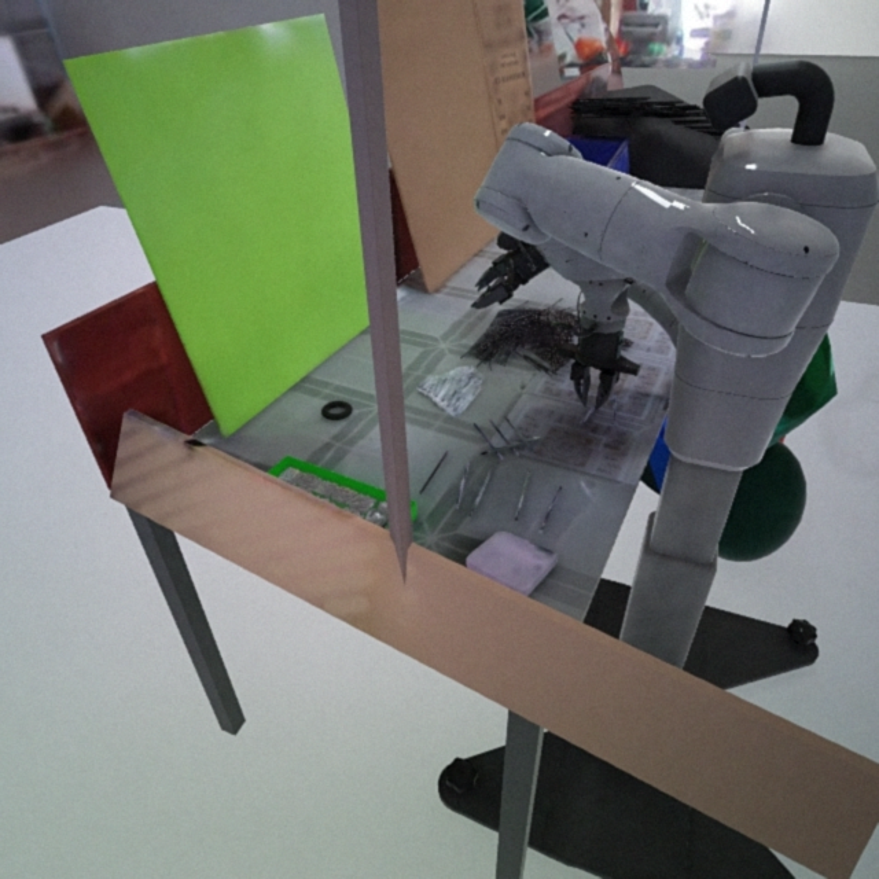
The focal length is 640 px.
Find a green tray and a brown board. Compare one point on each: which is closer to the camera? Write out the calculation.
Green tray: pixel (355, 485), depth ≈ 102.2 cm
Brown board: pixel (758, 767), depth ≈ 59.6 cm
Comparison: 59.6 < 102.2
Answer: brown board
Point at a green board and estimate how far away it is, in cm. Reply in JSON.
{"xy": [235, 128], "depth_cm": 112.2}
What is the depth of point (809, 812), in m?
0.58
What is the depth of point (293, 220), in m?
1.26
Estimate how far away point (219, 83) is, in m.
1.08
